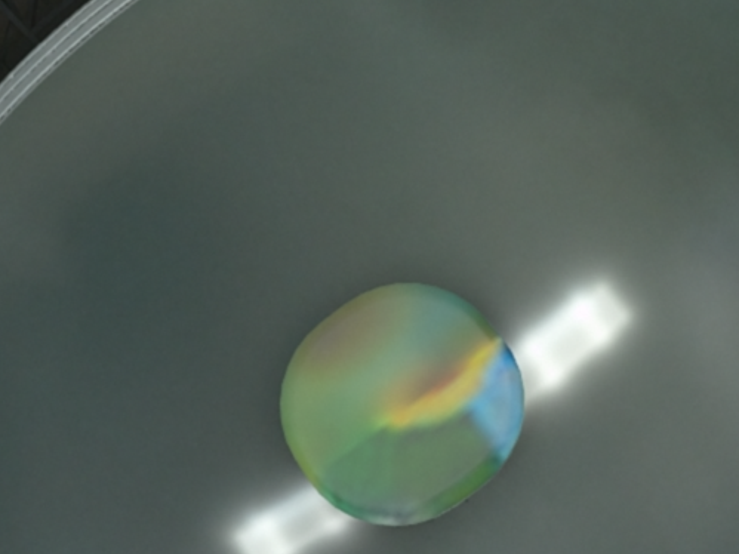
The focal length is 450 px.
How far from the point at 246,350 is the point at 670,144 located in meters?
0.125

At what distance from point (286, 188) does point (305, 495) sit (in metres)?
0.080

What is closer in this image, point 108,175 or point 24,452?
point 24,452

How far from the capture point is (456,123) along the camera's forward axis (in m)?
0.118

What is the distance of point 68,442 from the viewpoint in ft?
0.354

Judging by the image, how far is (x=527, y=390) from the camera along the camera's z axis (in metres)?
0.088

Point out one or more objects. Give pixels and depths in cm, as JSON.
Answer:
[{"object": "small coloured disc", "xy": [443, 382], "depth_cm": 8.1}]

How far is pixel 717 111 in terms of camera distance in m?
0.101

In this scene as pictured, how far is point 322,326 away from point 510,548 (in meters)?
0.061

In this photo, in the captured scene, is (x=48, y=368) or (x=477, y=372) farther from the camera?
(x=48, y=368)

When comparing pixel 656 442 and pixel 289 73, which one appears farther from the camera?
pixel 289 73

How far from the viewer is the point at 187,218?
0.418 ft

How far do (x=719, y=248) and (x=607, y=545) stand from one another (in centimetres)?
7.4

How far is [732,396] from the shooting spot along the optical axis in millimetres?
75

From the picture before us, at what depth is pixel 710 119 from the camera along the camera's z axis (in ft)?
0.330

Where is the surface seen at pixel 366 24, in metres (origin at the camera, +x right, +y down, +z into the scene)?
(0.000, -0.091, 0.144)

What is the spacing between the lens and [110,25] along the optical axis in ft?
0.688

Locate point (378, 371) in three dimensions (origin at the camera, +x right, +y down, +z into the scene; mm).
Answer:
(2, 18, 84)
